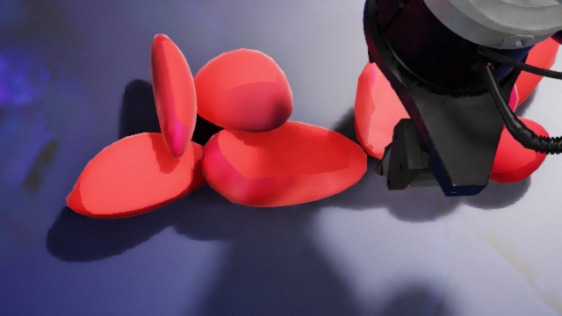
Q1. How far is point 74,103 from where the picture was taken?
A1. ~104.8 cm.

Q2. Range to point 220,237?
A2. ~103.1 cm.

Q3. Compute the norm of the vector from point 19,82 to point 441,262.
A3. ~25.3 cm.

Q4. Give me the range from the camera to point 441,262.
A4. ~103.2 cm.

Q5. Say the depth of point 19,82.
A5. ~104.9 cm.

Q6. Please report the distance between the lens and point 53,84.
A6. ~105.0 cm.

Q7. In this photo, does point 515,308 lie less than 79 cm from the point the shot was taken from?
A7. No.

